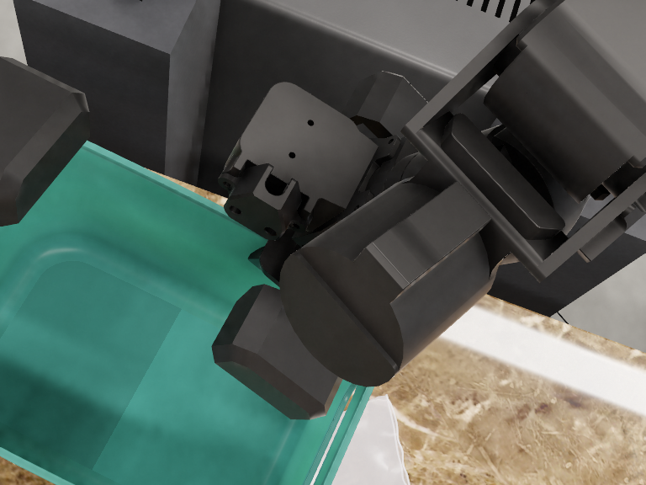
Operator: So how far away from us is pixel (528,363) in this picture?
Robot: 70.3 centimeters
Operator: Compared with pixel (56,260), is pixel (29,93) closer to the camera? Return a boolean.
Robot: true
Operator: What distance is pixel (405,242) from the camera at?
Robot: 29.8 centimeters
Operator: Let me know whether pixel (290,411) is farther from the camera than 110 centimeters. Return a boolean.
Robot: false
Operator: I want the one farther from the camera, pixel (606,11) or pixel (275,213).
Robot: pixel (275,213)
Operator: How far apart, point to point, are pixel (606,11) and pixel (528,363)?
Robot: 43.9 centimeters
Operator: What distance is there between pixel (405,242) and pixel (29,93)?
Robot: 15.8 centimeters
